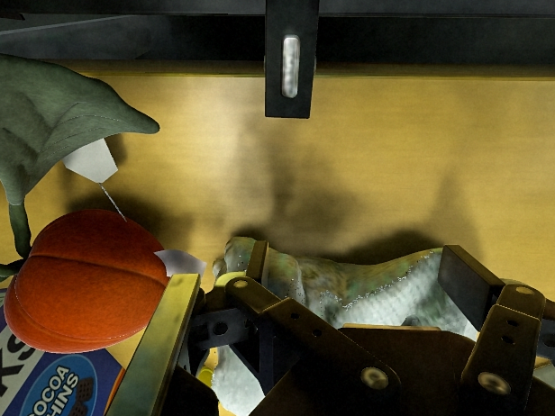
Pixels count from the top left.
whats closer to the camera point (304, 326) or the plush toy located at (112, 266) That would be point (304, 326).
whats closer to the camera point (177, 260) or point (486, 261) That would be point (177, 260).
whats closer to the camera point (368, 375) or point (155, 113) That would be point (368, 375).
I want to know how far the plush toy located at (112, 266) is from point (468, 349). (in meters) 0.143 m or so.
What's the camera depth reading for point (523, 331) in meters? It's roughly 0.083 m from the lens.
